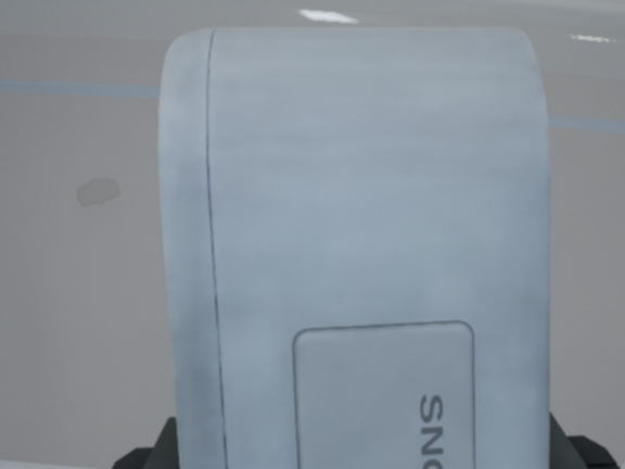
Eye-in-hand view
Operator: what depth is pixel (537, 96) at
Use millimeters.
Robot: 111 mm
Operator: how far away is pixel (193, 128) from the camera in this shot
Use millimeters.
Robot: 109 mm
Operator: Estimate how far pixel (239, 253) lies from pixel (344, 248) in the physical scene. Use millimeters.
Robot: 12 mm
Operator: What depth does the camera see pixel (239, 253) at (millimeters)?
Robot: 109 mm
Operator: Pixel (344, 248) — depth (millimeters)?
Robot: 110 mm
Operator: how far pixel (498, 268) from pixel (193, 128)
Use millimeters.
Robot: 40 mm
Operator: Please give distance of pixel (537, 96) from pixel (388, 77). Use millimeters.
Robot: 18 mm
